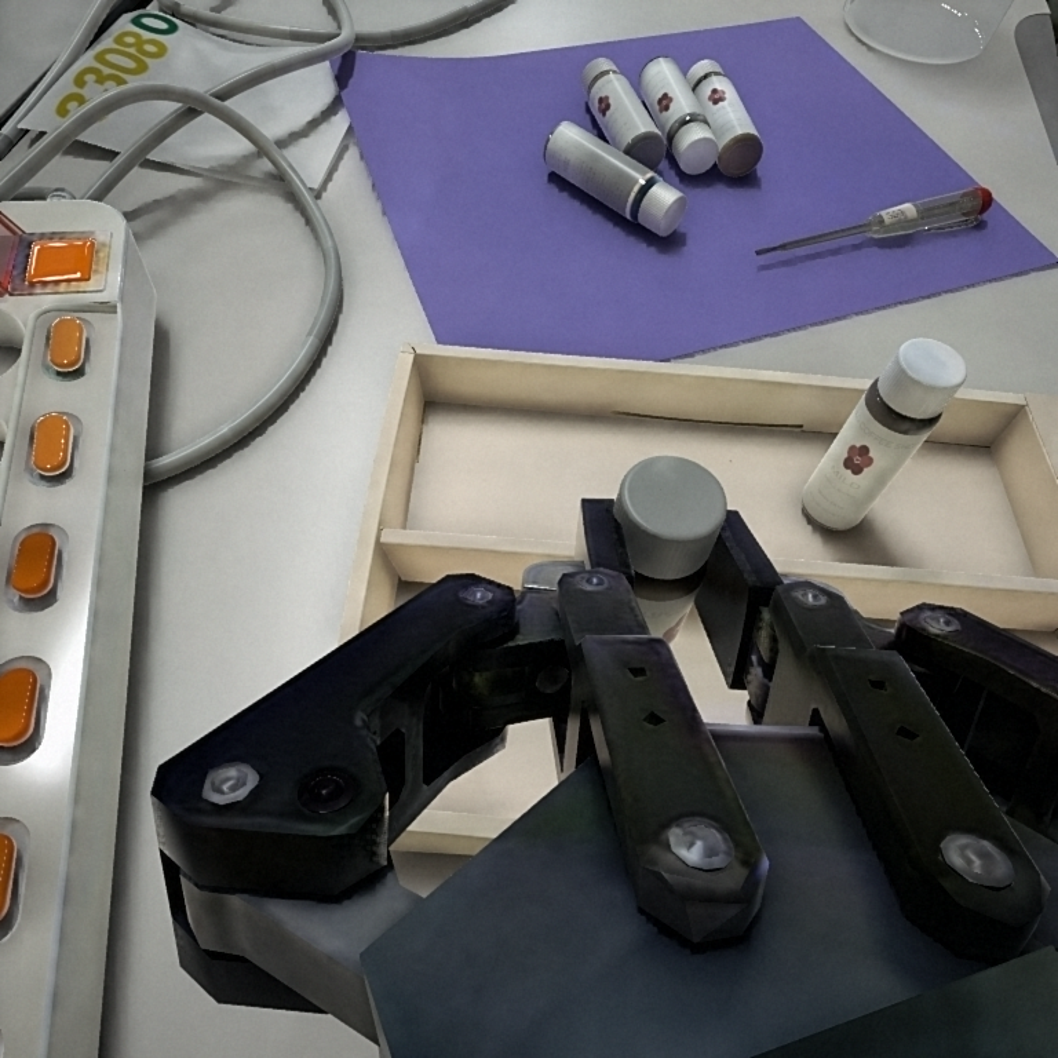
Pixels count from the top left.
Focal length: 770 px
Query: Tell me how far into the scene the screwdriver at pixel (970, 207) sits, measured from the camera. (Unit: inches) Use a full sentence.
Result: The estimated depth of the screwdriver at pixel (970, 207) from the camera is 15.6 inches.
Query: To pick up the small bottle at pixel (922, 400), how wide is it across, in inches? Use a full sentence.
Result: A grasp on the small bottle at pixel (922, 400) requires a jaw opening of about 0.9 inches.
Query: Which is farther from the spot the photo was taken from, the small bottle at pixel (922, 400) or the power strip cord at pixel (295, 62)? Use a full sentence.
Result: In terms of distance to the camera, between the small bottle at pixel (922, 400) and the power strip cord at pixel (295, 62) the larger belongs to the power strip cord.
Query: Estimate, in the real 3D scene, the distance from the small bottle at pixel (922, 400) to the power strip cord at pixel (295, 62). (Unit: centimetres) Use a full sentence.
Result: As the crow flies, the small bottle at pixel (922, 400) to the power strip cord at pixel (295, 62) is 33.5 centimetres.
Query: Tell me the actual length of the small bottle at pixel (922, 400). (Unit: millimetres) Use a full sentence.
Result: The true length of the small bottle at pixel (922, 400), not its pixel size, is 78 millimetres.
